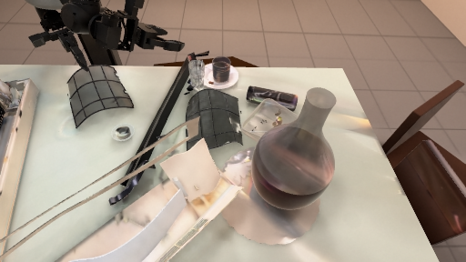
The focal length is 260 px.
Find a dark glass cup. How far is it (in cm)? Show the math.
Location: (219, 70)
Edge pixels: (221, 56), (221, 82)
Span in pixels = 82 - 56 = 26 px
True span ≈ 12.2 cm
Depth = focal length × true span / span in pixels = 260 × 12.2 / 26 = 122.0 cm
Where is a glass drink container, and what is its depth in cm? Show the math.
Location: (304, 176)
Edge pixels: (254, 147), (332, 149)
Span in pixels = √((332 - 254)² + (149 - 147)²) = 78 px
True span ≈ 21.5 cm
Depth = focal length × true span / span in pixels = 260 × 21.5 / 78 = 71.7 cm
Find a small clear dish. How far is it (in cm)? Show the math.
Location: (132, 130)
Edge pixels: (111, 131), (134, 131)
Span in pixels = 134 - 111 = 23 px
True span ≈ 8.5 cm
Depth = focal length × true span / span in pixels = 260 × 8.5 / 23 = 96.1 cm
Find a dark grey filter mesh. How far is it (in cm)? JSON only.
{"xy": [100, 95], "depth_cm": 106.7}
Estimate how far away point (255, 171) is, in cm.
76.9
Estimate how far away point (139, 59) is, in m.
2.491
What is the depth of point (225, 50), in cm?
265.1
